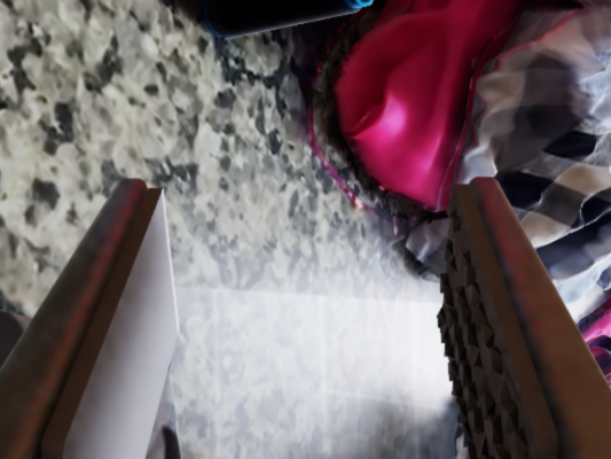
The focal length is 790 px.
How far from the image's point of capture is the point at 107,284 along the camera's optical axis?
90 millimetres

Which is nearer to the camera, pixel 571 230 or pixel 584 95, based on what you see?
pixel 584 95

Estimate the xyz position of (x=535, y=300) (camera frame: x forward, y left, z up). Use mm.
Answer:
(84, -24, -7)

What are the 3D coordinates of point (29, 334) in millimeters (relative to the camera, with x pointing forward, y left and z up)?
(80, 28, -10)

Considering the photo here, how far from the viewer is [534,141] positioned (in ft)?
1.055

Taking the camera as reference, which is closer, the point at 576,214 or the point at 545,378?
the point at 545,378

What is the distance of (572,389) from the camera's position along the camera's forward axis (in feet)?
0.234

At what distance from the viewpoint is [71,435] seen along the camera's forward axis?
0.070m

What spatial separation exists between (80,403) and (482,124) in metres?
0.269

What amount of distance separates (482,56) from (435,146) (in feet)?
0.129

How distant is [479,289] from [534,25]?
9.92 inches

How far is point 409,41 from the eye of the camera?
0.307 m

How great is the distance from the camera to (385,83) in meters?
0.308

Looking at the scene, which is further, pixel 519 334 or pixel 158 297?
pixel 158 297

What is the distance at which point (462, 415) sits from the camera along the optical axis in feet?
0.327

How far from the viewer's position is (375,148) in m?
0.311

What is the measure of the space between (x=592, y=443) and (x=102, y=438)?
0.153 ft
